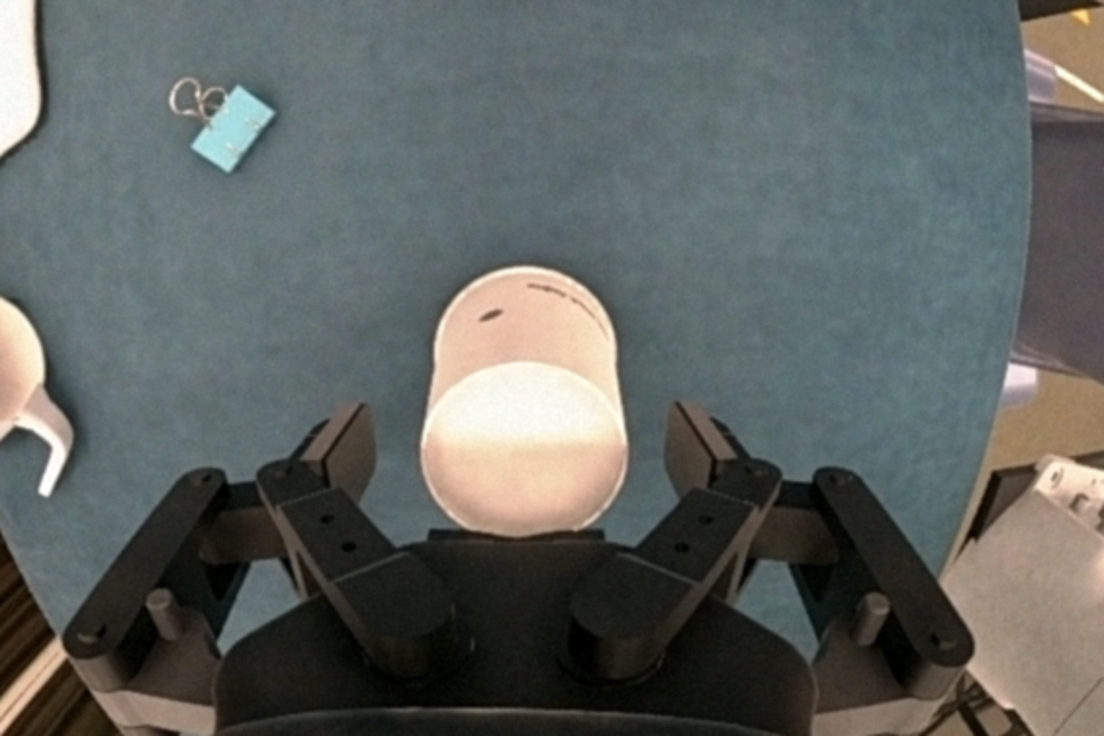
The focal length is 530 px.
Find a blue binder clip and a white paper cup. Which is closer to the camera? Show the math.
Blue binder clip: pixel (249, 108), depth ≈ 17.9 cm
White paper cup: pixel (509, 429), depth ≈ 13.6 cm
Comparison: 13.6 < 17.9
Answer: white paper cup
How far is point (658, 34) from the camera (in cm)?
17.4
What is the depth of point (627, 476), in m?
0.233
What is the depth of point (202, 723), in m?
0.055
